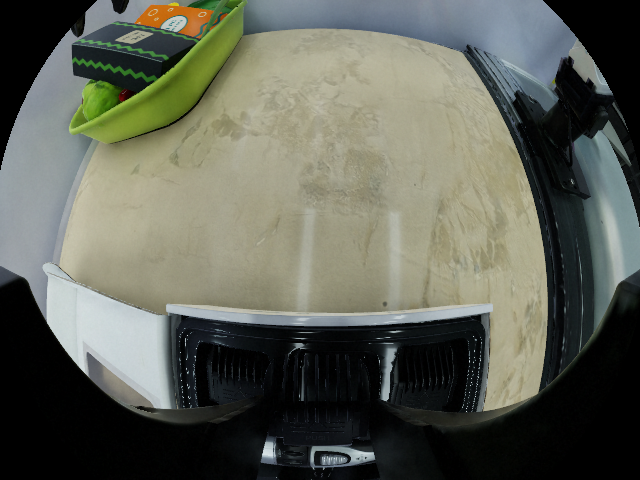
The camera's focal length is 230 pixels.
Input: How far does the green basket at pixel (183, 93) lie from the point of view of this shot?
Output: 8.0in
Input: how far sideways is the green basket at pixel (183, 93) from the tool tip
Output: left 6.6in
